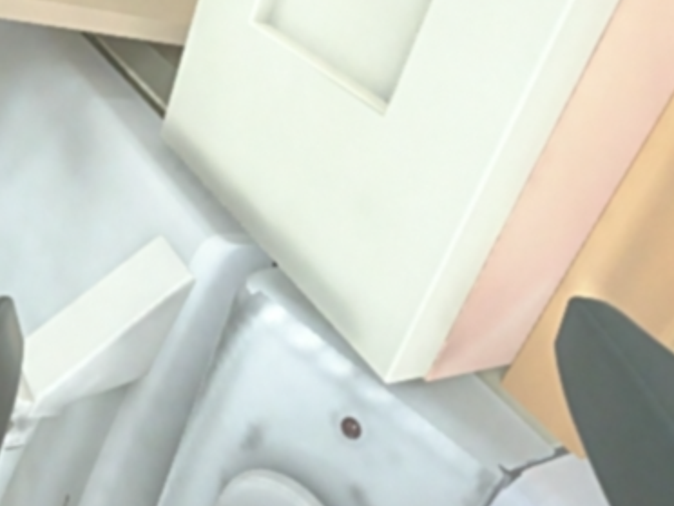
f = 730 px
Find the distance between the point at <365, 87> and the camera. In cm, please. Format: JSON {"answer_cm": 22.6}
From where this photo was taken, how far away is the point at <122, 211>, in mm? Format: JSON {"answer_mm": 307}
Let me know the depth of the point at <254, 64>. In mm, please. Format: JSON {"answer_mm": 254}
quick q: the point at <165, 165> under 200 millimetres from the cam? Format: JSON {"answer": false}
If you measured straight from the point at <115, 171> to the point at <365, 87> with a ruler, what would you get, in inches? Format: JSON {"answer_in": 5.5}
